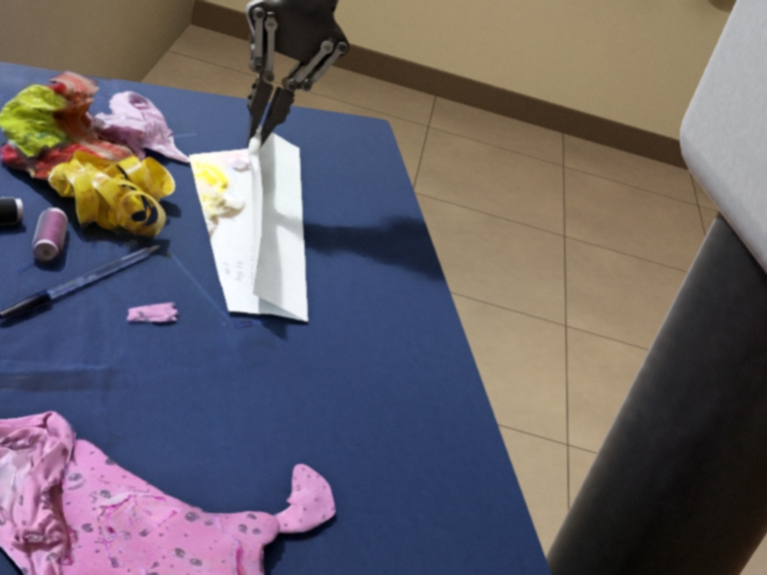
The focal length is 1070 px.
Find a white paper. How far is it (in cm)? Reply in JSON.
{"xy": [252, 250], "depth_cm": 93.4}
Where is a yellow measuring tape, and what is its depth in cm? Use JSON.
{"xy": [114, 210], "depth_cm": 88.9}
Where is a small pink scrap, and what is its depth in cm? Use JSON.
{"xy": [135, 313], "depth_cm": 82.6}
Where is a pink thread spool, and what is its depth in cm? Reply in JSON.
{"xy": [48, 224], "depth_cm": 85.9}
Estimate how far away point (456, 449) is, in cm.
79.2
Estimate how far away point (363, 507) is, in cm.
72.2
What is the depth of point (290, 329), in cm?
86.0
